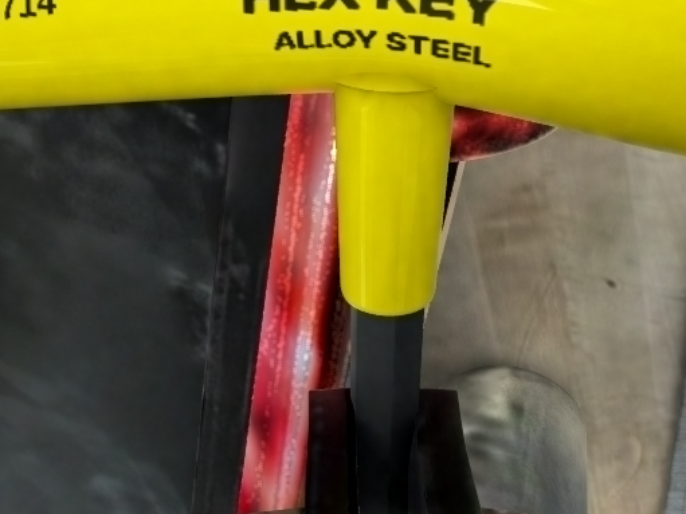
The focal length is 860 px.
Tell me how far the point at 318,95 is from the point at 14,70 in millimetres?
67

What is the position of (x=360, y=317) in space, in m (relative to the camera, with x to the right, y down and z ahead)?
(0.002, 0.008, 0.119)

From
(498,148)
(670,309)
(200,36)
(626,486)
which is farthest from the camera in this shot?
(626,486)

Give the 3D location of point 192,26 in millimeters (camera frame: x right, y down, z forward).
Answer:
(-17, -27, 99)

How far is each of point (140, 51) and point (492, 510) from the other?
74 millimetres

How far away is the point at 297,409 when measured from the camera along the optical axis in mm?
204

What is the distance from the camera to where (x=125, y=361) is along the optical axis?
210 millimetres

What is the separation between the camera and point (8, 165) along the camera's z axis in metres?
0.19

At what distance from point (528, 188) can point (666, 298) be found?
0.328ft

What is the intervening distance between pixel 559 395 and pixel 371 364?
0.42m

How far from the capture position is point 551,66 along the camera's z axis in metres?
0.09

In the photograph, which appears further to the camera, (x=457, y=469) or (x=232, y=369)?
(x=232, y=369)

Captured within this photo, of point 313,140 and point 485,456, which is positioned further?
point 485,456

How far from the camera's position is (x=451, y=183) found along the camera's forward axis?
1.312ft

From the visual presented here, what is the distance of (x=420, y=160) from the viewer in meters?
0.10

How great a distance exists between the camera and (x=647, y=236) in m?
0.47

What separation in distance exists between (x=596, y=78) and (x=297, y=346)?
117 mm

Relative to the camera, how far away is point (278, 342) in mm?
193

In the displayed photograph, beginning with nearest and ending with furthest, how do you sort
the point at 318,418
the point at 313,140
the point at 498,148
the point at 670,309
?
the point at 318,418, the point at 313,140, the point at 498,148, the point at 670,309

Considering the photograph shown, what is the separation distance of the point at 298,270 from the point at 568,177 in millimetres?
309

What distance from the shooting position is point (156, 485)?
22.7 cm

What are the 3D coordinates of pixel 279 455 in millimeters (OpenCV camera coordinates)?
(-15, 48, 210)
